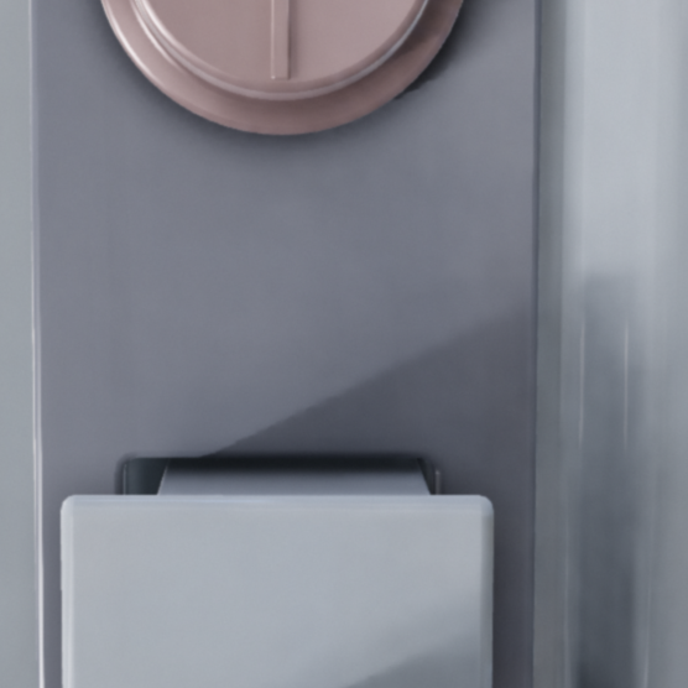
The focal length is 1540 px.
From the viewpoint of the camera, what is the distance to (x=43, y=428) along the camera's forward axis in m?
0.211

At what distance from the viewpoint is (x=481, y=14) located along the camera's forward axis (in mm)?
204

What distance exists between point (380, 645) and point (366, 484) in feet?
0.109

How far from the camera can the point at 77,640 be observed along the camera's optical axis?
177 mm

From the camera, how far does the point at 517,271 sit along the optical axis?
21.0cm

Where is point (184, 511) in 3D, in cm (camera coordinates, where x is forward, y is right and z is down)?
(17.6, -1.8, 1.9)

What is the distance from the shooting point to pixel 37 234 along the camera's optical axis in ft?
0.678

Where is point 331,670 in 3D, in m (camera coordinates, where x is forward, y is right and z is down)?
(0.179, -0.002, 0.037)

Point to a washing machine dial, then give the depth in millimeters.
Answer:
(259, 6), 185 millimeters

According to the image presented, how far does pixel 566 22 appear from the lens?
208 millimetres

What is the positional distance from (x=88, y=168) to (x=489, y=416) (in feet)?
0.210

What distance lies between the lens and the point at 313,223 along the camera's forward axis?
20.8 centimetres

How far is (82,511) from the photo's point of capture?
175 mm
